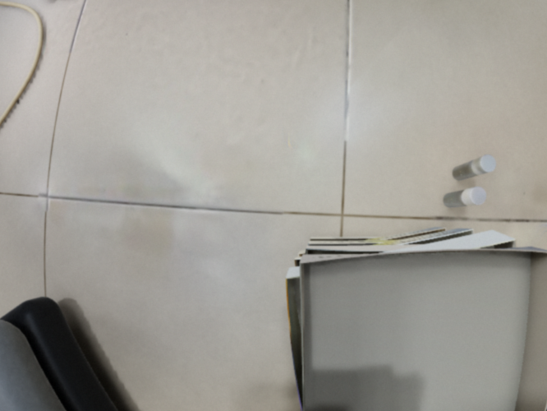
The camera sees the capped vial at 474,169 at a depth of 0.322 metres.
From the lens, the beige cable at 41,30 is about 0.462 metres away.
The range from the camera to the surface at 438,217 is 0.387 metres.
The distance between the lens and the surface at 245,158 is 0.417 metres.
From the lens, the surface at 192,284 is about 0.420 metres away.
